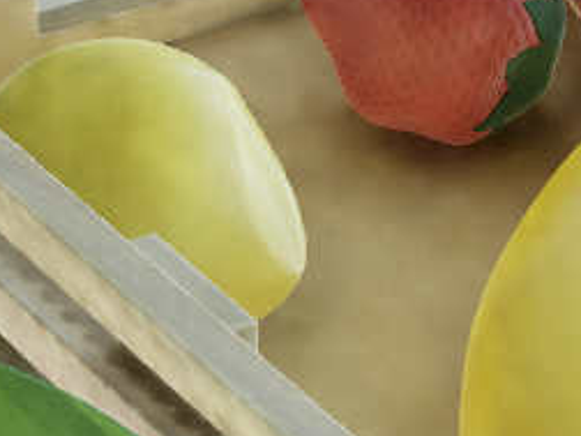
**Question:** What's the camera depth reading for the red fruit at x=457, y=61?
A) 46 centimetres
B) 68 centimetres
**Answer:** B

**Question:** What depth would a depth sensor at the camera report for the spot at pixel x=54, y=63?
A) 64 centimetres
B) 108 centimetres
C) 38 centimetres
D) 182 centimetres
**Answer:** A

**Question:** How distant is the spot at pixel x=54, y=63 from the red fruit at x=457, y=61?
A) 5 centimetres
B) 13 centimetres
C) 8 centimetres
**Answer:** C

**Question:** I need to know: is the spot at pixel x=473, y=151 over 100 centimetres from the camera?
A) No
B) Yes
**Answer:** A

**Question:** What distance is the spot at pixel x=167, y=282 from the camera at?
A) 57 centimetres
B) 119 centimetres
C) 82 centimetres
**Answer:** A

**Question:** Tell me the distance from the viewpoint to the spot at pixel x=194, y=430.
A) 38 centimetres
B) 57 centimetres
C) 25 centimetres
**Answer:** B

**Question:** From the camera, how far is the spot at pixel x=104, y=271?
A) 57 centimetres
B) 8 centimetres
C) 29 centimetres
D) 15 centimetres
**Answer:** A

